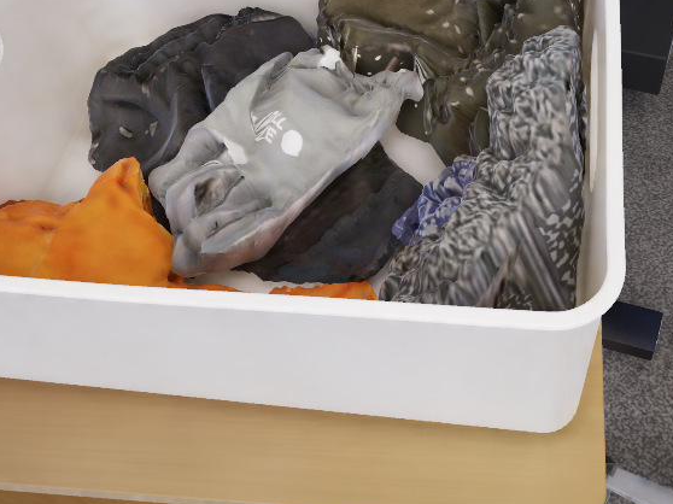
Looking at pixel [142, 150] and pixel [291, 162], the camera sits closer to pixel [291, 162].
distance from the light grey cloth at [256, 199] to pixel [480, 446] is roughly 7.5in
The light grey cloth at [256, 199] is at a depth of 18.4in.
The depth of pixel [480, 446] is 16.2in.
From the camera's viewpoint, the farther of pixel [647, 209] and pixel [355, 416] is pixel [647, 209].
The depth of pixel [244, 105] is 19.1in.
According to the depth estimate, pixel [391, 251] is 18.3in from the camera.
